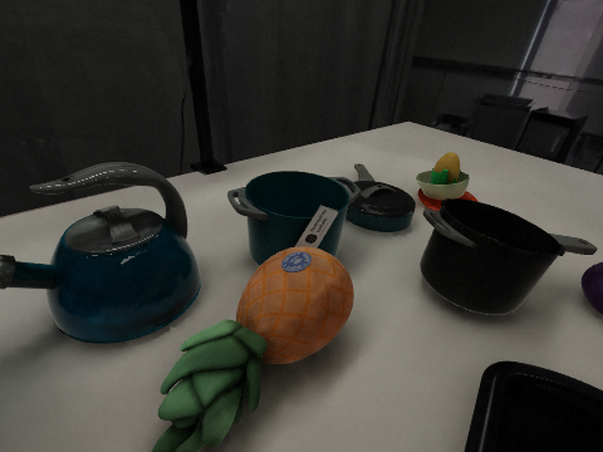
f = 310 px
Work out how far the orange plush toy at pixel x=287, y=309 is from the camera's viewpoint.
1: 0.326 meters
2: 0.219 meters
2: 0.219 meters
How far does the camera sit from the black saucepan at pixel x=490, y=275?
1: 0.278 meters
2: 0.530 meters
1: 0.278 meters
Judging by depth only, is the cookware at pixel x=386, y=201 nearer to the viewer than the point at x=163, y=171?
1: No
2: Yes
2: Yes
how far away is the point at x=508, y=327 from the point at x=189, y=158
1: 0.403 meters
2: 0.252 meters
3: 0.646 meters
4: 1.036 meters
4: 1.036 meters
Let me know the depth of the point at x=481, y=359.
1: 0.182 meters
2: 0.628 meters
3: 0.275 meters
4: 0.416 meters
3: 0.275 meters
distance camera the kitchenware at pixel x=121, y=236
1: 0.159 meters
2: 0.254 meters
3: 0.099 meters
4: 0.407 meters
2: 0.254 meters
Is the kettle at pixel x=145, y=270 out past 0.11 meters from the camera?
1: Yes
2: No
1: Yes
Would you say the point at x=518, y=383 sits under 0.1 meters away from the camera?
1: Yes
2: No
2: No
